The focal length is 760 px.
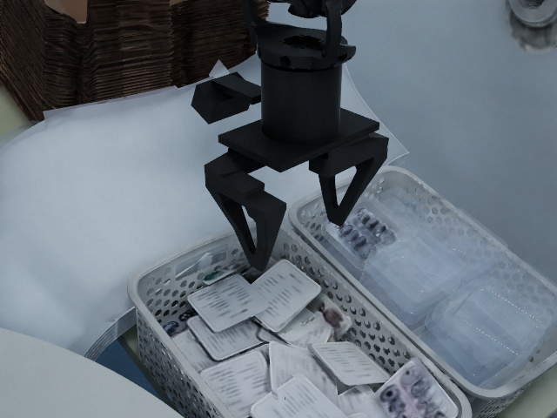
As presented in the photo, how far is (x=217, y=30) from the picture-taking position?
3.245 feet

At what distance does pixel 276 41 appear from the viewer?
0.524 m

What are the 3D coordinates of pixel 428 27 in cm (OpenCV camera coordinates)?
(31.1, -37.6, 158.0)

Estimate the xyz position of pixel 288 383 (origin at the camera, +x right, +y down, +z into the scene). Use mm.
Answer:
(9, 155, 674)

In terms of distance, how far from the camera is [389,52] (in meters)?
1.686

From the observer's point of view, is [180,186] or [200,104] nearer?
[200,104]

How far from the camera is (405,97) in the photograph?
1.691 m

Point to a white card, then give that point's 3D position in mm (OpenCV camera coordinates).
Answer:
(279,296), at (1, 87, 760)

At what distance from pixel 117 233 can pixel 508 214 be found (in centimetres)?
101.1

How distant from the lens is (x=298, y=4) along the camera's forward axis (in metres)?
0.476

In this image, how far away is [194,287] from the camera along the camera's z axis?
2.548ft

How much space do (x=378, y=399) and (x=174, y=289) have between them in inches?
8.79

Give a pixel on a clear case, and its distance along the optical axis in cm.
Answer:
[458,256], 71.6 cm

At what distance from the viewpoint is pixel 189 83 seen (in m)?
1.024

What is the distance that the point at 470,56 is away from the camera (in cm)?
152.1

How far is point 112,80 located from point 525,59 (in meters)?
0.852

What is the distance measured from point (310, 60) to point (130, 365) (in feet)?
4.134

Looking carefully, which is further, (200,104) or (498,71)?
(498,71)

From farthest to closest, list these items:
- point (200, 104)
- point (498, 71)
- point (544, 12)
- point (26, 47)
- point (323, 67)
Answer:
point (498, 71) → point (544, 12) → point (26, 47) → point (200, 104) → point (323, 67)
